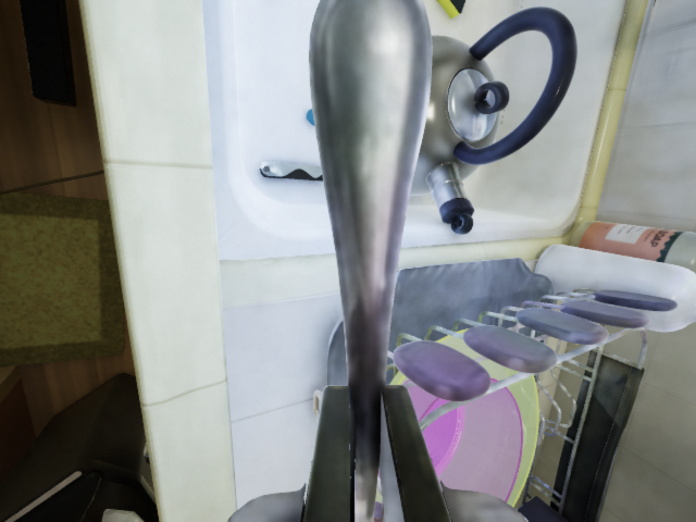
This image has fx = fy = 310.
- Find the depth of the utensil seen at <291, 174>. Give it in cm. Answer in a sentence.
- Its depth is about 39.1 centimeters.
- Find the depth of the dish rack seen at <440, 300>. Give it in cm. Answer in a sentence.
- Its depth is about 30.6 centimeters.
- Find the depth of the kettle lid seen at <474, 103>. Give it in cm. Answer in a sentence.
- Its depth is about 33.0 centimeters.
- Find the depth of the steel kettle seen at <445, 162>. Give it in cm. Answer in a sentence.
- Its depth is about 35.3 centimeters.
